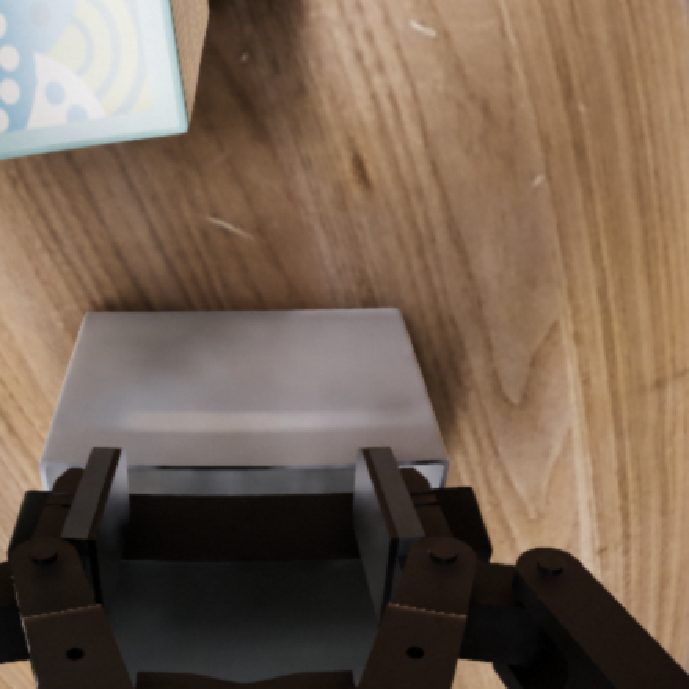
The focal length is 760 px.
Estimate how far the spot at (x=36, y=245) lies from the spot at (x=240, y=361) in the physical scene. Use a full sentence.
The vector from the spot at (x=240, y=361) to the spot at (x=36, y=245) has a length of 7.9cm.

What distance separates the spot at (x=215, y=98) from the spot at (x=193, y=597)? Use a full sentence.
The Euclidean distance from the spot at (x=215, y=98) to the spot at (x=193, y=597) measures 14.3cm.

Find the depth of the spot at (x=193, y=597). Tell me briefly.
From the lens, the spot at (x=193, y=597) is about 17.1cm away.

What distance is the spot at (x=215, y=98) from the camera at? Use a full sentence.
Along the camera's viewing axis, the spot at (x=215, y=98) is 21.9cm out.

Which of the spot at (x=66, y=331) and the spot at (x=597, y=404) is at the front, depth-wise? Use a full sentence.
Between the spot at (x=66, y=331) and the spot at (x=597, y=404), the one closer to the camera is the spot at (x=66, y=331).

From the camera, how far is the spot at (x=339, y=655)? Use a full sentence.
The z-distance from the camera to the spot at (x=339, y=655) is 19.1cm.

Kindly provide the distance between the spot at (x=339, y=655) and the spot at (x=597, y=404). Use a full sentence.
Between the spot at (x=339, y=655) and the spot at (x=597, y=404), the distance is 16.7cm.

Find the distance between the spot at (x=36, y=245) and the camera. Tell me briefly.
Measured from the camera, the spot at (x=36, y=245) is 23.6cm away.

